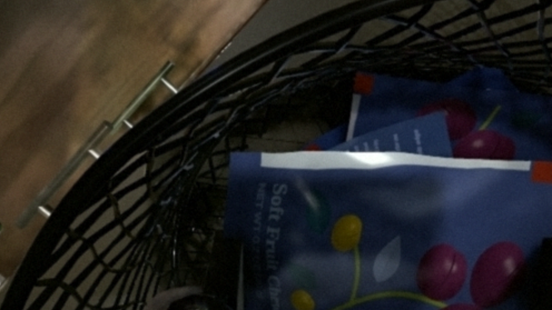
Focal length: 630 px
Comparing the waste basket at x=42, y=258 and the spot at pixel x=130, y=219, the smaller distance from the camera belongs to the waste basket at x=42, y=258.
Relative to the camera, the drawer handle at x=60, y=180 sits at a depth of 56.9 centimetres.
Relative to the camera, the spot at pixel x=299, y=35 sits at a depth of 8.7 centimetres.
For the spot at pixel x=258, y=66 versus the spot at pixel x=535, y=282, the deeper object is the spot at pixel x=535, y=282.
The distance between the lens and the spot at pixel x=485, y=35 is 19.5 centimetres.
